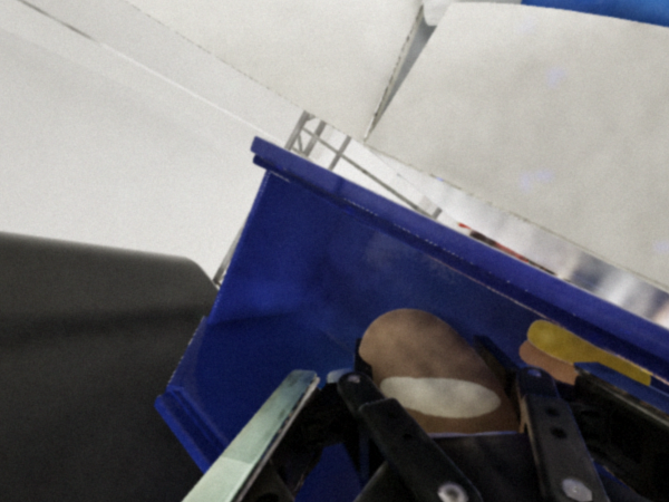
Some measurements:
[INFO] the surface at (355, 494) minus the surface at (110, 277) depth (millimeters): -119
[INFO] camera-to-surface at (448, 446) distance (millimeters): 80
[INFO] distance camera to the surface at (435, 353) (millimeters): 118
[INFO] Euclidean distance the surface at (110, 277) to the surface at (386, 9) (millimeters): 257
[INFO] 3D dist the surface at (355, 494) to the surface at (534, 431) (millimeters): 95
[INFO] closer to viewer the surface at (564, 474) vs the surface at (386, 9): surface at (564, 474)
